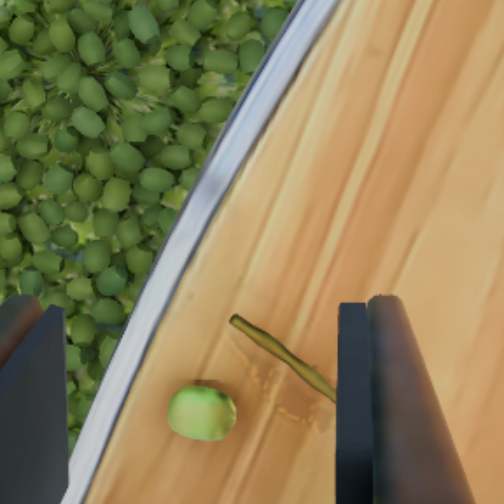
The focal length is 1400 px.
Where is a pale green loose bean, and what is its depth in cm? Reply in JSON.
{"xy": [202, 410], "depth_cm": 27.6}
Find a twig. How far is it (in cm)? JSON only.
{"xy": [314, 382], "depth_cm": 28.0}
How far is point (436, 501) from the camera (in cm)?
9.9
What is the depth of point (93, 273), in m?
0.57
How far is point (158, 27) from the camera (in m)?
0.55
